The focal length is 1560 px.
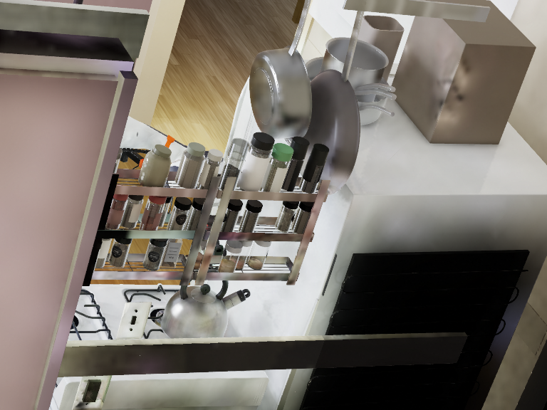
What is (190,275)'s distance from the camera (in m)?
3.985

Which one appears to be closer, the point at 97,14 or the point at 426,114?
the point at 97,14

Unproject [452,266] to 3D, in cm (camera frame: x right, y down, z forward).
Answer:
(50.7, 17.5, 441.7)

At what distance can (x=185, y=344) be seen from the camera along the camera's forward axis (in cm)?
410.5

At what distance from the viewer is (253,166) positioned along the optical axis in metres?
3.889

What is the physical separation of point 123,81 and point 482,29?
1403 mm

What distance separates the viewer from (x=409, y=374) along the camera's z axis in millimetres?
4620

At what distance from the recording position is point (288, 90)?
3981 mm

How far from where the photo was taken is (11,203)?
3.464 metres

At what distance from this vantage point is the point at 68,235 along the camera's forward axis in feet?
11.734

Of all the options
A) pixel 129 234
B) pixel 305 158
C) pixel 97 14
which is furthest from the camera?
pixel 305 158

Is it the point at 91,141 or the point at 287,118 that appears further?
the point at 287,118

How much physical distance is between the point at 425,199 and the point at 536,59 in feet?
2.623

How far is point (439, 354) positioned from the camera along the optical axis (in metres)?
4.518

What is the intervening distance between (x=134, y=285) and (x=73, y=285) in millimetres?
1114

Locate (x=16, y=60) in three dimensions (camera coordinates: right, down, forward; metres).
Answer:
(-0.543, -0.305, 3.297)

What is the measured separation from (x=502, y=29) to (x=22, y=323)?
1.671 metres
